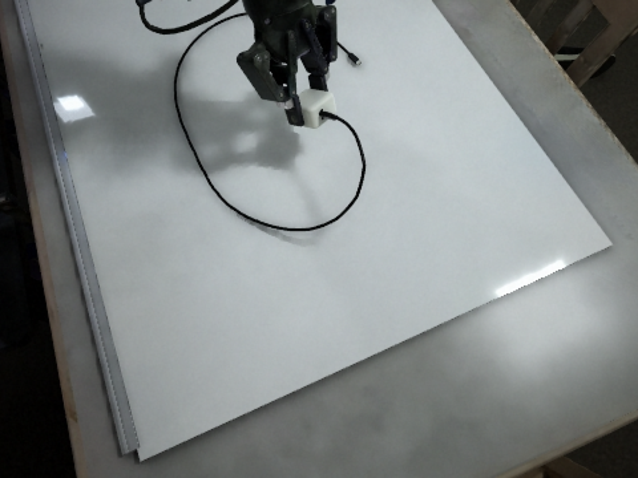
spatial distance the surface at (542, 193) to the white charger seen at (307, 98) = 13 in
depth at the white charger seen at (307, 98) = 21 in
the surface at (20, 395) camera range = 48 in
depth separation the surface at (427, 434) to the surface at (636, 460) = 26 in
